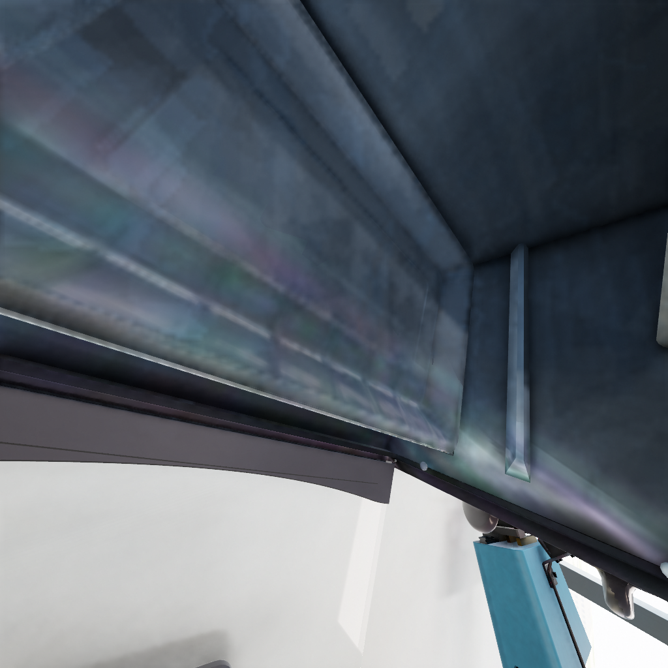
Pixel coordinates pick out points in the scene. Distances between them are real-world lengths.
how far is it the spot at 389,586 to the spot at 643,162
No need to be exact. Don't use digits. thirty-five centimetres
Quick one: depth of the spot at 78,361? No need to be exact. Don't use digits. eight centimetres
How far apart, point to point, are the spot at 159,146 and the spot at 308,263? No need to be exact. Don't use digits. six centimetres
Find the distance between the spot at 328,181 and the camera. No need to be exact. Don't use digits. ten centimetres
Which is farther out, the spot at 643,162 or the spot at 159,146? the spot at 643,162
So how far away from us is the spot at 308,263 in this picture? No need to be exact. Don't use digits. nine centimetres
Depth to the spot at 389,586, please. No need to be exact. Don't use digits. twenty-one centimetres
